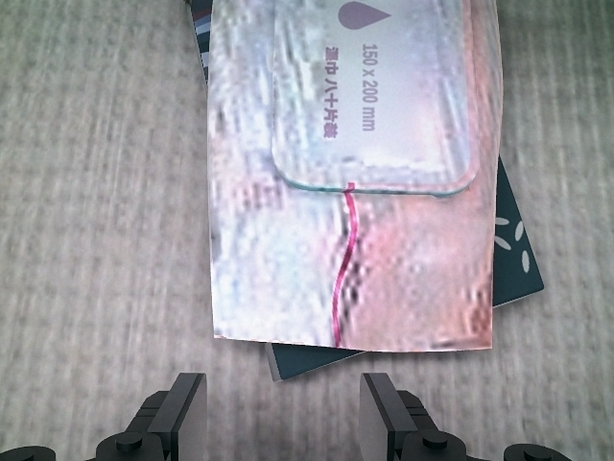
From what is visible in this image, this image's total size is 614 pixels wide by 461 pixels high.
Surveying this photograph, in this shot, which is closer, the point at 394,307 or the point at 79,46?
the point at 394,307

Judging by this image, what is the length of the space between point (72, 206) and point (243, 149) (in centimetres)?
7.7

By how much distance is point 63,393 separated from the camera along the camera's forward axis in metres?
0.187

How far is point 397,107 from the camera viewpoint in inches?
6.95

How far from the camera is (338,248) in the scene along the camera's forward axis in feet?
0.549

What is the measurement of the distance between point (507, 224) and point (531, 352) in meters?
0.048

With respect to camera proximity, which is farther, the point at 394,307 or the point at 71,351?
the point at 71,351

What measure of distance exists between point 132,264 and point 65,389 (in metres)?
0.048

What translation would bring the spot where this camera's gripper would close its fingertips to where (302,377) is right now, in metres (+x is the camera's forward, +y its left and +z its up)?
(0.044, -0.005, -0.002)

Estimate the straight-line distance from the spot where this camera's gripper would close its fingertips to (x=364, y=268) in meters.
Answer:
0.049

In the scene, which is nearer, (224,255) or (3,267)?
(224,255)

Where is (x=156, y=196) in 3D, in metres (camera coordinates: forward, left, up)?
(0.209, 0.057, 0.013)

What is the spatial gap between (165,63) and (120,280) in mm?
92

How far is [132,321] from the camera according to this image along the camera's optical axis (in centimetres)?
19.5

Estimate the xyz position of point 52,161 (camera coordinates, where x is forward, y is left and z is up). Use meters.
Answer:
(0.212, 0.099, 0.027)

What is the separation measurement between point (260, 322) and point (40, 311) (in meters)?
0.086

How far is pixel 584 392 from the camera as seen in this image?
19.5 cm

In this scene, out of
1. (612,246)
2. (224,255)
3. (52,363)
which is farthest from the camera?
(612,246)

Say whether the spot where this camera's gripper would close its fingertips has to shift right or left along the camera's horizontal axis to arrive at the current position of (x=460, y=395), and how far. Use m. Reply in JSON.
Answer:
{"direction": "right", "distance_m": 0.060}

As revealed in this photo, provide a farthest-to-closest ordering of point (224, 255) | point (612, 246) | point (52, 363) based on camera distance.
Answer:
point (612, 246) → point (52, 363) → point (224, 255)

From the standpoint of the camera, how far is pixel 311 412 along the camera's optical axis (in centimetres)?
18.9

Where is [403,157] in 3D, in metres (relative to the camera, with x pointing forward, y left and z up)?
(0.172, -0.030, 0.023)

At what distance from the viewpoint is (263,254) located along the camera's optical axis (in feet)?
0.548

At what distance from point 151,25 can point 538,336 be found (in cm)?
19.9

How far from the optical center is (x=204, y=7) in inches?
8.52

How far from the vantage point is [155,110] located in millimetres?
220

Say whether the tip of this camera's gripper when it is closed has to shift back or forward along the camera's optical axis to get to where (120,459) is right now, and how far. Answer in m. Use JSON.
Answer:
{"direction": "back", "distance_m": 0.047}
